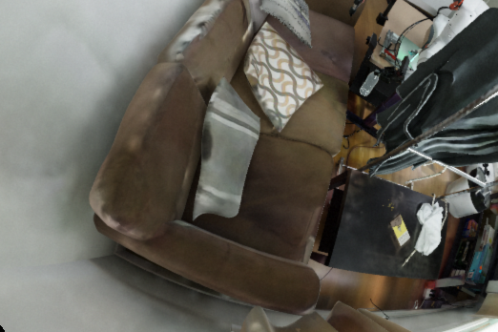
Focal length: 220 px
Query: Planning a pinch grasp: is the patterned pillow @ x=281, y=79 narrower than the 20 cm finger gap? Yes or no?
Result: no
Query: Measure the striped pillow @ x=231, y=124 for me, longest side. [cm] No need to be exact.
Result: approximately 58 cm
